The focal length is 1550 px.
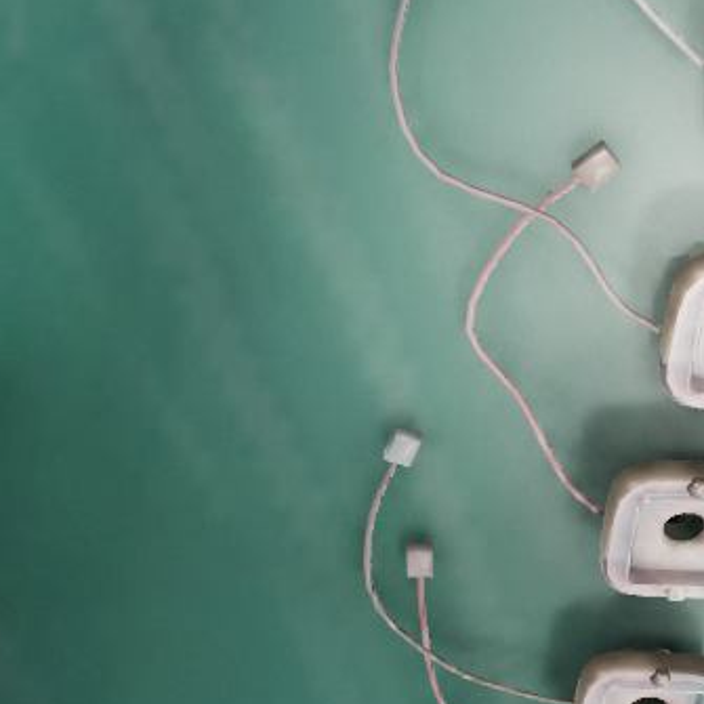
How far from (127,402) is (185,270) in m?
0.03

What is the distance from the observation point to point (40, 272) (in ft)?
0.74

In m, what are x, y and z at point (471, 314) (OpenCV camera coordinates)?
(0.017, -0.005, 0.224)

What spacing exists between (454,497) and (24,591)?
7.5 centimetres

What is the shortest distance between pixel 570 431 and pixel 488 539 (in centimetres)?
2.5

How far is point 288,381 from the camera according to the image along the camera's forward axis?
0.774 feet

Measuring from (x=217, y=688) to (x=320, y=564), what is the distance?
0.04m

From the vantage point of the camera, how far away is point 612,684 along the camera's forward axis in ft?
0.83

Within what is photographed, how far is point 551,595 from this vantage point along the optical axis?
0.850ft

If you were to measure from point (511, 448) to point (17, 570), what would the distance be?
8.5cm

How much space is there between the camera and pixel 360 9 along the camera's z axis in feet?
0.67

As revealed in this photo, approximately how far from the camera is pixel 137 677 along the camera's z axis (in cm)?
27.1

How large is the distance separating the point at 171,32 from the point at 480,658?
0.400ft

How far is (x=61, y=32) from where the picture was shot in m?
0.21

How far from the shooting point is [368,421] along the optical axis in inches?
9.45

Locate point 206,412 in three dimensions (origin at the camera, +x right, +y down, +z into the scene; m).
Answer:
(-0.022, 0.009, 0.240)

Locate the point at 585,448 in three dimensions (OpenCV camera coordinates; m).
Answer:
(0.036, 0.015, 0.242)

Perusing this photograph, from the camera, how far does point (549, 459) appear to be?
0.23 metres
